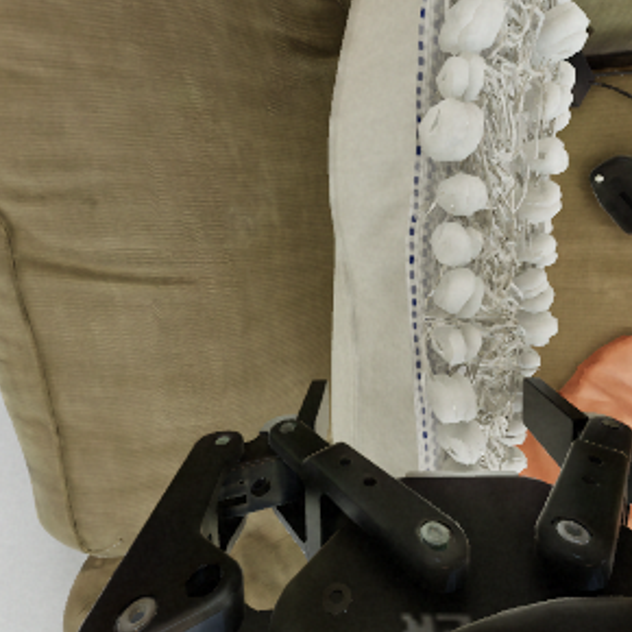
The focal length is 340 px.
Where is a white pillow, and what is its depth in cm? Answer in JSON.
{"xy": [434, 140], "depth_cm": 10.7}
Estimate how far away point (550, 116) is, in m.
0.15
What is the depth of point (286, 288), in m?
0.36
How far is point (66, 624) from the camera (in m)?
0.32
